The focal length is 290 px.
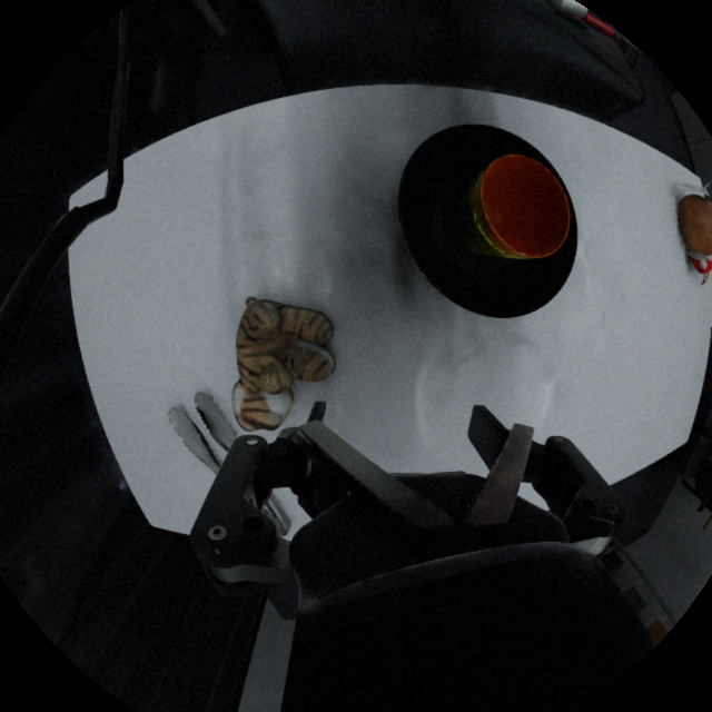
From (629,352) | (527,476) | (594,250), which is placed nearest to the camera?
(527,476)

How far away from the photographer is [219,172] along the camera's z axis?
0.247 m

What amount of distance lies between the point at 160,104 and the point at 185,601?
1.728m

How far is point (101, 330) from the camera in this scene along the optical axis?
293 millimetres

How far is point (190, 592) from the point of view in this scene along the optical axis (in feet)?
2.066

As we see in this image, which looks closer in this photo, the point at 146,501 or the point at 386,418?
the point at 386,418

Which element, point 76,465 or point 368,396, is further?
point 76,465

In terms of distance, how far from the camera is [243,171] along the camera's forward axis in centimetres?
24.7

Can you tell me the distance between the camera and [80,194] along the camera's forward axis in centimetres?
24.0

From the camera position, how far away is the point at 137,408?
320mm

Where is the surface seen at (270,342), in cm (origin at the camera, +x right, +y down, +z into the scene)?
(-7.1, -1.2, 23.3)

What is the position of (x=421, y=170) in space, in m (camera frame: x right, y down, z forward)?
(0.058, -0.165, 0.216)

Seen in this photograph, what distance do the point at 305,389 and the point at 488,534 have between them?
0.261 meters

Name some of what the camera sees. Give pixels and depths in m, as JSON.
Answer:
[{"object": "orange cup", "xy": [526, 213], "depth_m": 0.198}, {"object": "yellow cup", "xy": [464, 221], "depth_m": 0.199}]

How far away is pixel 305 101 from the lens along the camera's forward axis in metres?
0.225

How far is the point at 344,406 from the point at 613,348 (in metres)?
0.376

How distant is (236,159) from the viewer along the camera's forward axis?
0.797 ft

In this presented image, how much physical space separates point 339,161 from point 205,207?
15.3cm
